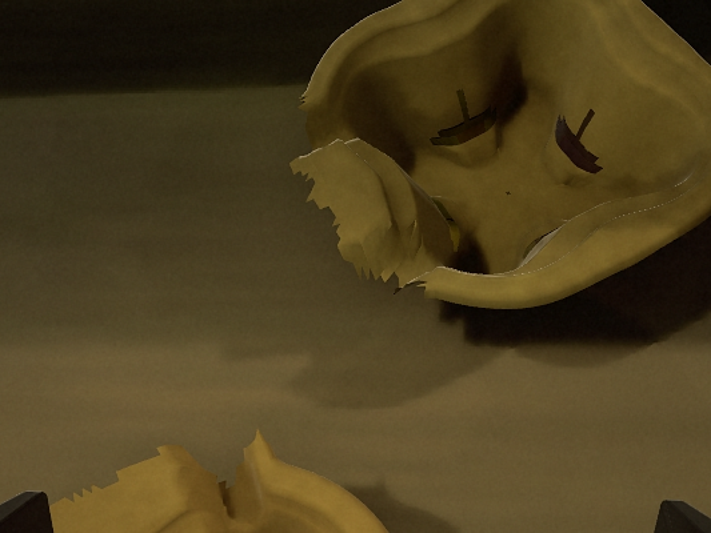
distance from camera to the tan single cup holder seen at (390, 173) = 201 mm
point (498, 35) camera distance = 234 mm
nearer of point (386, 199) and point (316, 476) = point (316, 476)
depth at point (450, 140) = 245 mm
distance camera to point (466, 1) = 226 mm
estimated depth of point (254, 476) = 170 mm
